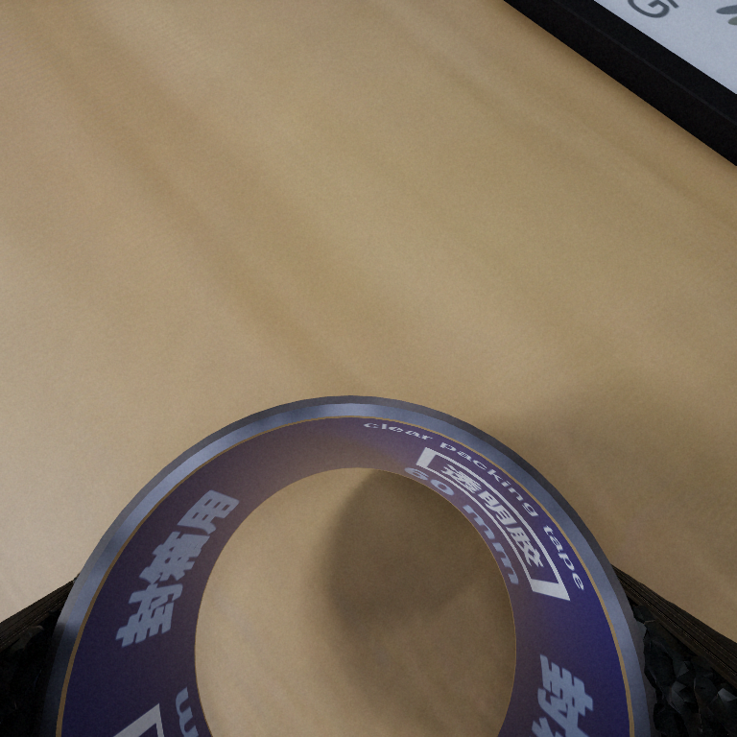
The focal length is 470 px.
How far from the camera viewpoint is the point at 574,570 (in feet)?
0.240

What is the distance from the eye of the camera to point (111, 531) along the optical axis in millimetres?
70

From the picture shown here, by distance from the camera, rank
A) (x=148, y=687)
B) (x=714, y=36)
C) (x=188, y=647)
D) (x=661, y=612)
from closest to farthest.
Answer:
(x=661, y=612) < (x=148, y=687) < (x=188, y=647) < (x=714, y=36)

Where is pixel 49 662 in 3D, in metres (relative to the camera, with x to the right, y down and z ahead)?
(-0.044, 0.040, 0.064)

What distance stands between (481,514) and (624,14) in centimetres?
25.3

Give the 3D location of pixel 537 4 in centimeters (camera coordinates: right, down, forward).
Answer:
(8.3, -17.9, 22.9)

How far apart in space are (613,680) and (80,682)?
3.01 inches

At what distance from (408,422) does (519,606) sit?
0.062 meters

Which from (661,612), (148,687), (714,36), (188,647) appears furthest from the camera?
(714,36)

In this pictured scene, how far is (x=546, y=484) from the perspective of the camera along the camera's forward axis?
0.073 meters

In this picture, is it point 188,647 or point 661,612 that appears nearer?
point 661,612

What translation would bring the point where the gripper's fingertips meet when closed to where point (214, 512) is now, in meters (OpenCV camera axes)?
(-0.029, -0.011, 0.003)

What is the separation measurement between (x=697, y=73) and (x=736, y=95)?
0.062 ft

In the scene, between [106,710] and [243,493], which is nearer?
[106,710]

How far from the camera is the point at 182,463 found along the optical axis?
0.242 feet

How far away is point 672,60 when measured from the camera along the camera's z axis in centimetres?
20.5

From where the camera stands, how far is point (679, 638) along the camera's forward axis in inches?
2.34

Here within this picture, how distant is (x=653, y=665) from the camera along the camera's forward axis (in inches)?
2.43

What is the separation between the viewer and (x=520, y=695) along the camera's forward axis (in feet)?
0.334

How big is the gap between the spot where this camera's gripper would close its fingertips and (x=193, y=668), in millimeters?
49

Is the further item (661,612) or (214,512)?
(214,512)

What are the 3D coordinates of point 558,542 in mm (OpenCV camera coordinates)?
(30, 28, 74)

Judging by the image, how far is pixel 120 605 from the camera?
75mm

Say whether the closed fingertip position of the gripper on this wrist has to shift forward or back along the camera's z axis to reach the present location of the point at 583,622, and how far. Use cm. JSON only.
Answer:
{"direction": "back", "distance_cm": 2.0}

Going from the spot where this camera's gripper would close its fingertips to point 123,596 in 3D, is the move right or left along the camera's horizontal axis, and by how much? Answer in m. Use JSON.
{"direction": "left", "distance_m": 0.037}

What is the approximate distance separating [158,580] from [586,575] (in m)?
0.074
